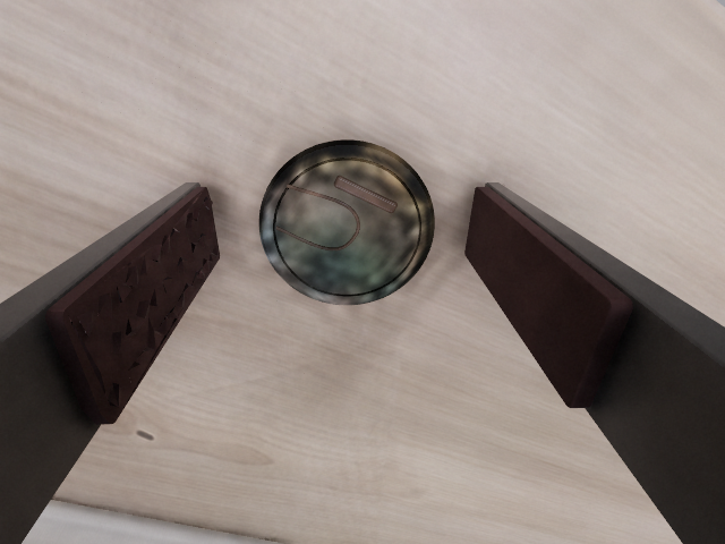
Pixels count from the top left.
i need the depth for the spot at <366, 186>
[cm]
The spot at <366, 186> is at a depth of 9.7 cm.
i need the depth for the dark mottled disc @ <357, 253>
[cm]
The dark mottled disc @ <357, 253> is at a depth of 10.5 cm.
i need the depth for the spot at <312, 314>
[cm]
The spot at <312, 314> is at a depth of 11.8 cm.
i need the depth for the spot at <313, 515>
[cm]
The spot at <313, 515> is at a depth of 16.9 cm.
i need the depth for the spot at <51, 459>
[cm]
The spot at <51, 459> is at a depth of 4.4 cm.
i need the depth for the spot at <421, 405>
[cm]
The spot at <421, 405> is at a depth of 13.9 cm.
